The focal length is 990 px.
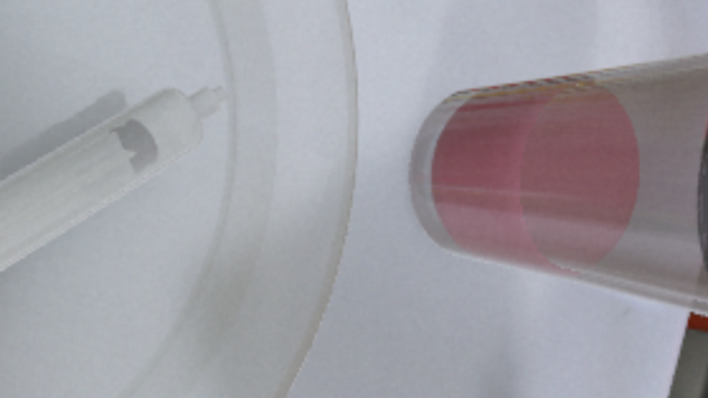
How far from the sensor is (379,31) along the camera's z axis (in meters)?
0.298

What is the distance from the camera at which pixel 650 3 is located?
383 mm

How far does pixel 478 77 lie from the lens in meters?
0.326

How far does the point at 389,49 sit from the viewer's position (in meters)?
0.301

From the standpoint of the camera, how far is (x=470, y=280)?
33.0 cm

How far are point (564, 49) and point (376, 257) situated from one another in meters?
0.106

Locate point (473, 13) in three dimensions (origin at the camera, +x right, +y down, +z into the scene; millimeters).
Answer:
(36, -58, 323)

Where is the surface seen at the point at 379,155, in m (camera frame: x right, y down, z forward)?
(0.007, -0.013, 0.300)

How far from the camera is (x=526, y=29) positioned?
0.340m

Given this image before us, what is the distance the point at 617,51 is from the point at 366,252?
5.24 inches

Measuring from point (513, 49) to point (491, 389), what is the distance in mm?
113

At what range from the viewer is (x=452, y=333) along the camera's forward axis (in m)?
0.326

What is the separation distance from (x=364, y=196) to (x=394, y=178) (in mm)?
13

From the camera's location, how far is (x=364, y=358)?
11.87 inches
